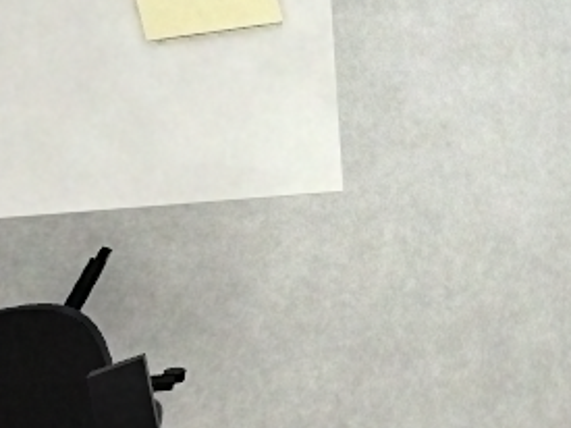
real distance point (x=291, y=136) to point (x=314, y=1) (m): 0.24
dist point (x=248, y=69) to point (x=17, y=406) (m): 0.67
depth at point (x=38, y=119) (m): 0.72
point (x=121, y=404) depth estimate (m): 0.78
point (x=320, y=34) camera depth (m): 0.77
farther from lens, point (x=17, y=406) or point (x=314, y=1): point (x=17, y=406)
